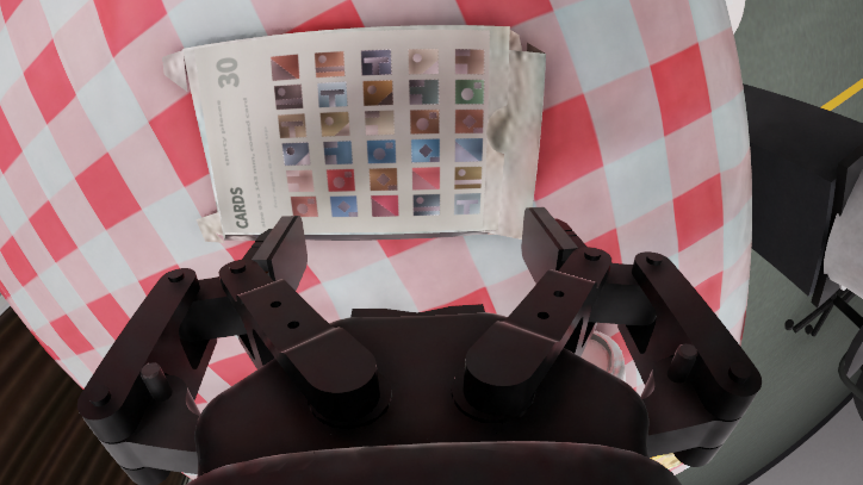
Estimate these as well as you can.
How far left or right of the fingertips is the white card box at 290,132 (inches)? Return JSON. Count right as positive.
=> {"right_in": -2.1}
In this image, how far are the gripper's fingertips from the spot at 222,370 (inches)? Return JSON.
=> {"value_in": 7.7}
Q: how far are the fingertips from the spot at 122,199 (inches)? Return JSON.
=> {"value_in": 6.9}
Looking at the image, does the spot at 68,361 sit to the right of the end effector? Return JSON.
=> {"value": false}
Depth to the white card box, please. Measure in inches. Return JSON.
=> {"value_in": 6.6}
In the image, to point at the white card box, up or down for the end effector? Return JSON.
=> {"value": "up"}
